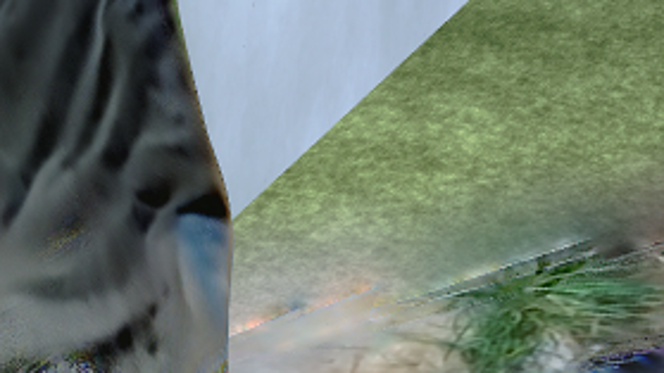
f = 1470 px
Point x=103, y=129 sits 2.17 m from the camera.
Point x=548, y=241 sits 3.41 m from the camera.
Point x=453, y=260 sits 3.29 m from the camera.
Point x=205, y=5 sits 2.98 m from the camera.
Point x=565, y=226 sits 3.48 m from the camera.
